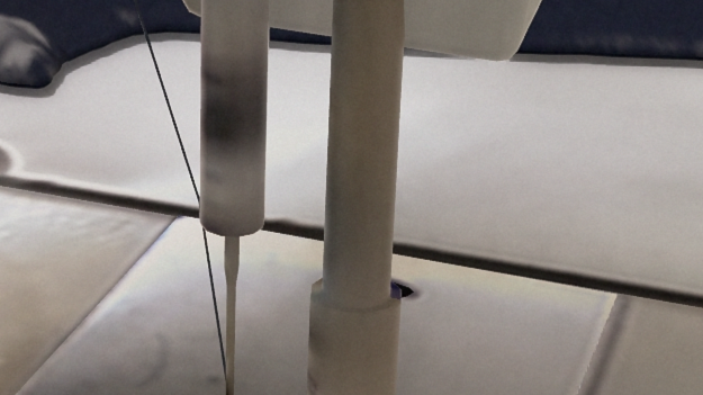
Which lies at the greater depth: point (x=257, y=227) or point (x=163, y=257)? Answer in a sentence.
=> Comparing point (x=163, y=257) and point (x=257, y=227), the more distant object is point (x=163, y=257).
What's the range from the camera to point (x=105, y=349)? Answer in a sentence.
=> Along the camera's viewing axis, point (x=105, y=349) is 9.7 in out.
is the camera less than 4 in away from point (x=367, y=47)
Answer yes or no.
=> No.
